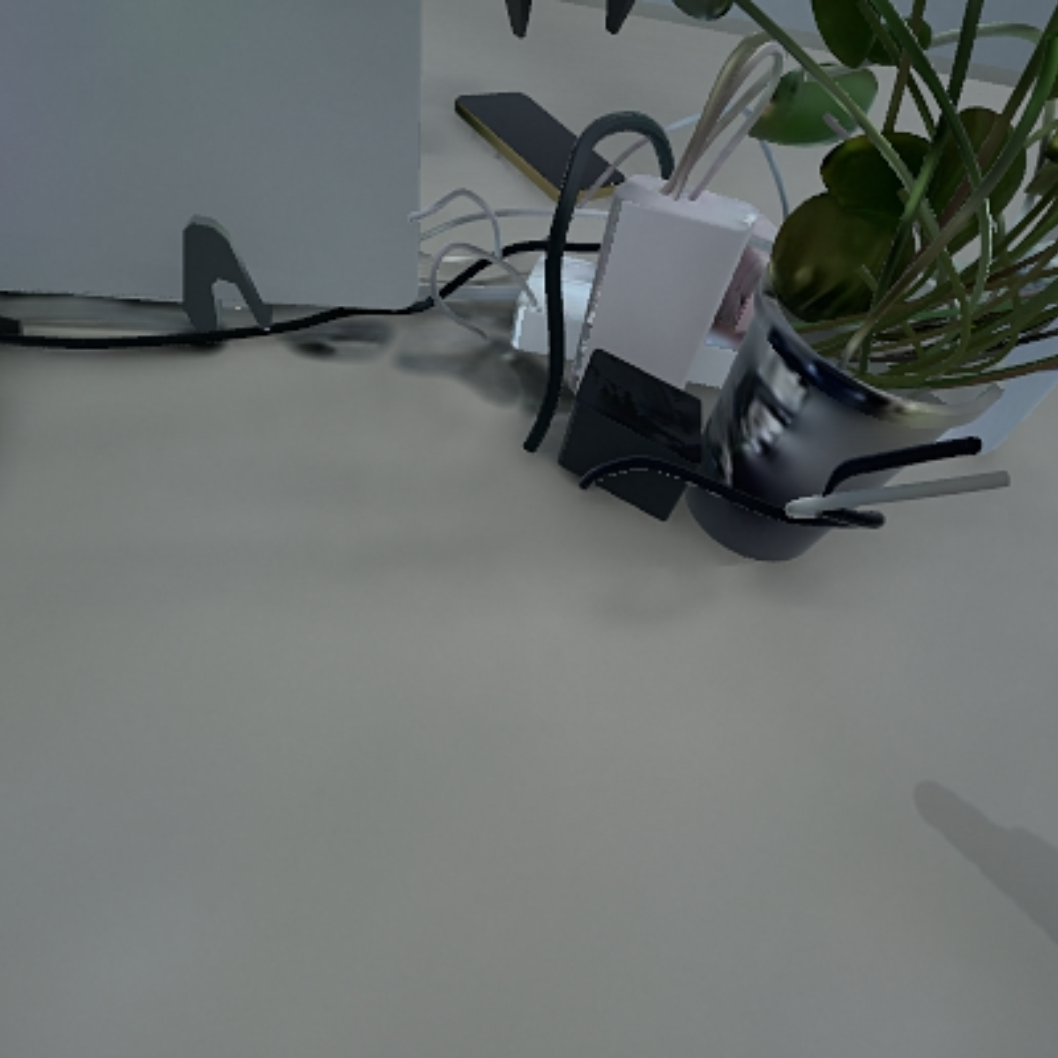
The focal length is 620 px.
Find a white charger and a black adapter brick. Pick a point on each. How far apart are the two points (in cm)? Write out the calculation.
White charger: at (702, 231), depth ≈ 29.0 cm
Black adapter brick: at (659, 429), depth ≈ 30.1 cm
Gap across the image ≈ 9.2 cm
Depth gap = 30.1 − 29.0 = 1.1 cm
Straight-line distance = √(gap across the image² + depth gap²) = √(9.2² + 1.1²) = 9.3 cm
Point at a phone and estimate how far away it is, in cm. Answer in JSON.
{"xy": [522, 128], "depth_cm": 53.3}
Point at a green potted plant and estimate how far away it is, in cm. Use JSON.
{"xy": [802, 358], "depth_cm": 23.2}
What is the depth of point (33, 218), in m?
0.28
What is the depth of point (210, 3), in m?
0.23
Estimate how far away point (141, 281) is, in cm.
31.6
